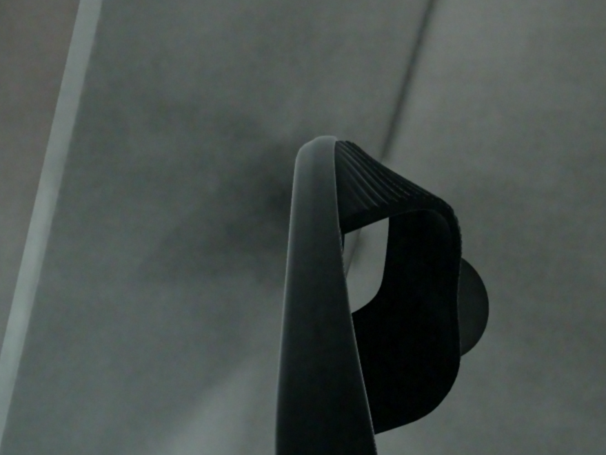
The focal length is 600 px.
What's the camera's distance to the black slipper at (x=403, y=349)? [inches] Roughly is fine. About 11in.
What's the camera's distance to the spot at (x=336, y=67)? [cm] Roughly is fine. About 32cm.
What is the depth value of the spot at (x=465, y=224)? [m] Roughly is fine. About 0.37m.
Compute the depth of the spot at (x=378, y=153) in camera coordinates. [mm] About 391mm.
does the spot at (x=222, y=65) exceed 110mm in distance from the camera Yep.
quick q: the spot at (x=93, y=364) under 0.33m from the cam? Yep.
